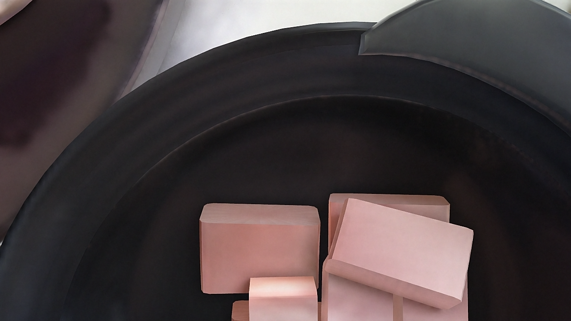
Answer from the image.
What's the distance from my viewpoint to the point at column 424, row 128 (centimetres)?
18.0 centimetres

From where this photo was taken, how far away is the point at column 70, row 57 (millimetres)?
165 millimetres

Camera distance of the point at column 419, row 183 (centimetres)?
20.1 centimetres

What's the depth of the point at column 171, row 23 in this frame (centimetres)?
18.4 centimetres

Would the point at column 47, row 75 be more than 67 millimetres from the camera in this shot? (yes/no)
Yes

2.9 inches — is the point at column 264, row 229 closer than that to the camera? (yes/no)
No

